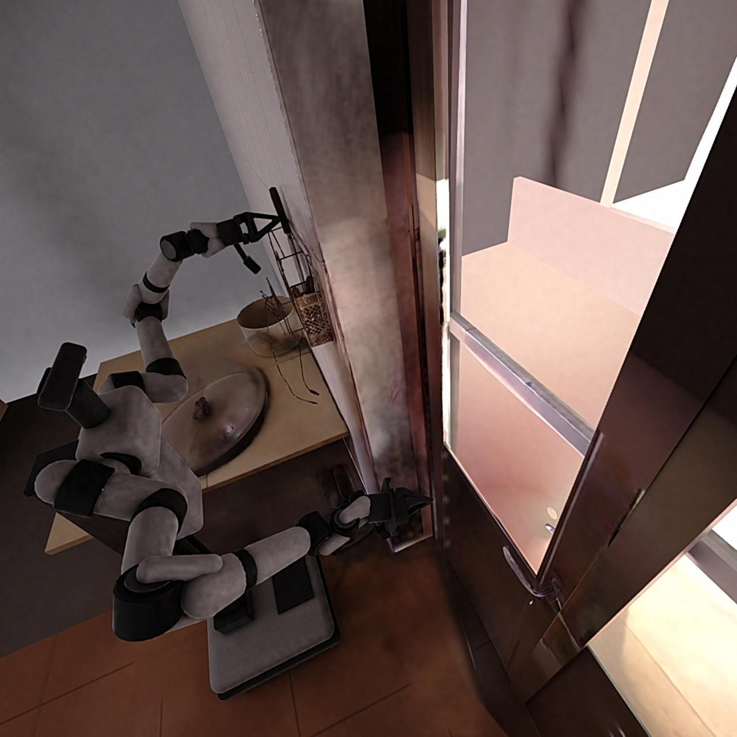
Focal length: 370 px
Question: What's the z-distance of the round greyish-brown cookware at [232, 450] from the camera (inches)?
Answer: 62.0 inches

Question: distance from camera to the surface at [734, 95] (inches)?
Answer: 9.7 inches

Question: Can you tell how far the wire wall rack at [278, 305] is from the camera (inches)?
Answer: 37.0 inches

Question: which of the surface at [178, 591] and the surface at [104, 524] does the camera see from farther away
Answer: The surface at [104, 524]

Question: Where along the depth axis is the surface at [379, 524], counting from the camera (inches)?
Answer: 32.4 inches

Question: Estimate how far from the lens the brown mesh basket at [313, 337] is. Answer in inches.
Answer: 36.1 inches

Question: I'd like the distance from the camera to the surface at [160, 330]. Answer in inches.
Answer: 42.5 inches

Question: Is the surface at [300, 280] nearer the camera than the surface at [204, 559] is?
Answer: No

